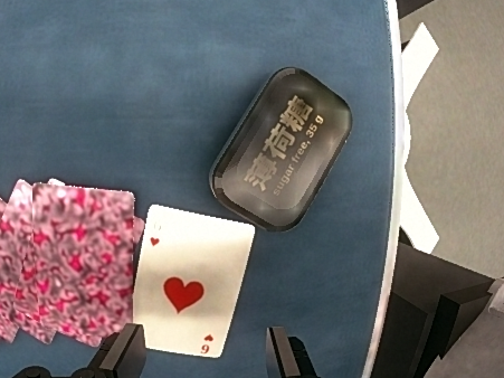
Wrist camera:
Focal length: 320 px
Tool frame: the black tin at (282, 141)'s up/down offset from the tool axis? No need to be exact. -> 9 centimeters up
Would you say the pink card at (67, 294) is less than 16 centimeters from the gripper's fingertips? True or false? -> true
How far left or right of the fingertips is the black tin at (282, 141)? No need to be exact. -> 3 centimeters right
Could you work out the full three-part move from my fingertips to the spot at (262, 166)? No need to be exact. -> 3 centimeters right, 8 centimeters up, 2 centimeters forward
